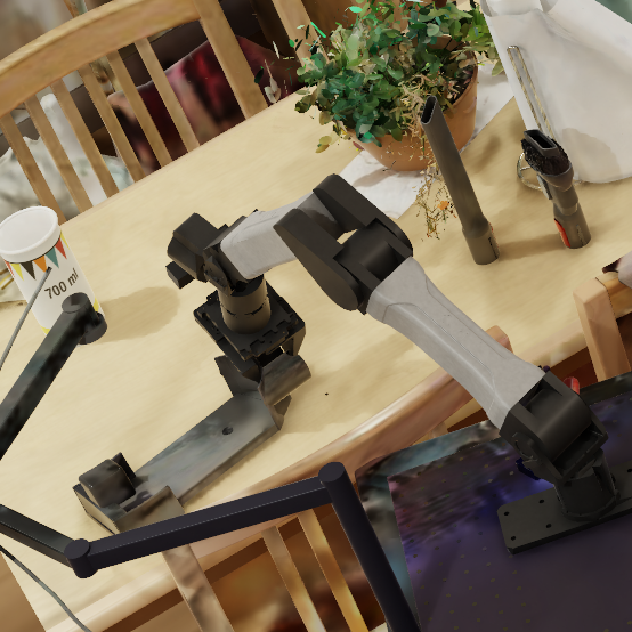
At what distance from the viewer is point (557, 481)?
303.9 centimetres

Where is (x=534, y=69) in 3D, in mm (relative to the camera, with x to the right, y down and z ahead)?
(267, -302, 3562)

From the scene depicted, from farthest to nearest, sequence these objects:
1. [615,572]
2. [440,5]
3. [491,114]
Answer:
[440,5] > [491,114] > [615,572]

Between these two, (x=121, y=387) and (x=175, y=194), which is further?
(x=175, y=194)

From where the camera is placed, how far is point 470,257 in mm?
3631

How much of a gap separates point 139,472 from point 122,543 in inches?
22.79

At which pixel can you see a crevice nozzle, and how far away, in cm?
(463,205), 355.3 cm

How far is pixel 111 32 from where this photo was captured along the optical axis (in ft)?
13.666

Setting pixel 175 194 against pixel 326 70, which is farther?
pixel 175 194

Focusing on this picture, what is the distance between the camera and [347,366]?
3.553 m

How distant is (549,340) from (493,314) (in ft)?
0.324

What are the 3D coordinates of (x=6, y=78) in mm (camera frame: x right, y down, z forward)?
(-441, -338, 4137)

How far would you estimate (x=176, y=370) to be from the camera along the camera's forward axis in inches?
144.17

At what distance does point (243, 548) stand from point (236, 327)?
260mm

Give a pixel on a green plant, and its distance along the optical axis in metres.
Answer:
(386, 113), 3.623 metres

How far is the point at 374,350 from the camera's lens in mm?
3558

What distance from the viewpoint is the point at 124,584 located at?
3395 mm

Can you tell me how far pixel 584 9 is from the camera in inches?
139.16

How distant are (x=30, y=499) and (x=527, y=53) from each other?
2.683 feet
